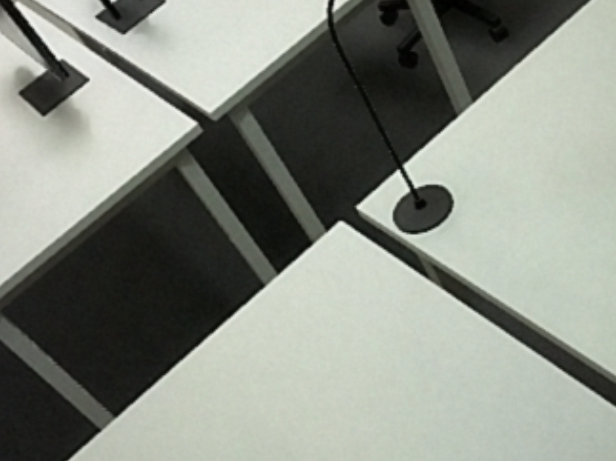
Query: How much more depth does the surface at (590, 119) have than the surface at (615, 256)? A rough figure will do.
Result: 0.2 m.
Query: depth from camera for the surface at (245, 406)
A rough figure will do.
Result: 1.5 m.
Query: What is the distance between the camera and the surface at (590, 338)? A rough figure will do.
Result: 1.3 m.
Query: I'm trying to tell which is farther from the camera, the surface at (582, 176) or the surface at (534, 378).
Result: The surface at (582, 176).
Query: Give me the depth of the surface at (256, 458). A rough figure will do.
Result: 1.4 m.
